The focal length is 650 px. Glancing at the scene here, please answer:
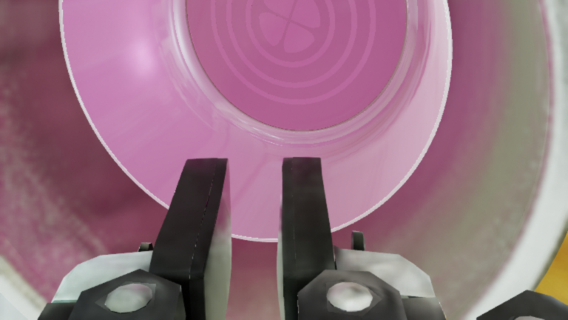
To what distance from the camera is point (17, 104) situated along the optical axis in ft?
0.688

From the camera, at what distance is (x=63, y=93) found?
22.5 centimetres

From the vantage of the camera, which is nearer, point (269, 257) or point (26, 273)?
point (26, 273)

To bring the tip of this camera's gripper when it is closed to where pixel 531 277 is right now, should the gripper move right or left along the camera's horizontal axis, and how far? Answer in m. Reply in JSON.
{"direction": "right", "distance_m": 0.056}

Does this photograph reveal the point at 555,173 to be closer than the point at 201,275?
No

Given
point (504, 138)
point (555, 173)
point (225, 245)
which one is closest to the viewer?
point (225, 245)

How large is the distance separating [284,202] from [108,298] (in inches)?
1.27

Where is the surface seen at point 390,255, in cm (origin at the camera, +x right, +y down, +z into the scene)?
(1.4, 1.3, 8.9)

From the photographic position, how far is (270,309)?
0.682ft

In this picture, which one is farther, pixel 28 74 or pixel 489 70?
pixel 28 74

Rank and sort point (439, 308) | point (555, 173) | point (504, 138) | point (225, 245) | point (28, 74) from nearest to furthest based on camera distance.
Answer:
point (439, 308)
point (225, 245)
point (555, 173)
point (504, 138)
point (28, 74)

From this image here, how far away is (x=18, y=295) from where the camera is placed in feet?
0.627

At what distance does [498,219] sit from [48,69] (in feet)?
0.501

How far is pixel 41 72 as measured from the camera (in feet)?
0.713

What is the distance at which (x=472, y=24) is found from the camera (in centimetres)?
19.3

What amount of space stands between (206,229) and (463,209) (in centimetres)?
11.5

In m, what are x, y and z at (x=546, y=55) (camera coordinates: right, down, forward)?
(0.052, -0.021, 0.127)

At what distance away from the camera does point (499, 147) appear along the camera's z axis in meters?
0.178

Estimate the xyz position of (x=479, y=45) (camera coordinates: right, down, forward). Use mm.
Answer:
(58, -34, 192)

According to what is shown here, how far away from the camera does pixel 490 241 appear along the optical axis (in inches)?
6.14

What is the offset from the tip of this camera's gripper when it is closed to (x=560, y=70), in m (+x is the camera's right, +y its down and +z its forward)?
(0.055, -0.025, 0.001)

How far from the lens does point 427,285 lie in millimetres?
83

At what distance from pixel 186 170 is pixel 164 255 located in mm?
25

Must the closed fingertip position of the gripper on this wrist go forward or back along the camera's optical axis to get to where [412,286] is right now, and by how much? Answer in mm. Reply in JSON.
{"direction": "back", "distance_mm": 34}

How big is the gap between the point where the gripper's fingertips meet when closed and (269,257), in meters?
0.114

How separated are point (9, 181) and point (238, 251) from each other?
79 mm

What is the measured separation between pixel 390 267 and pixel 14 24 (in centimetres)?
16.5
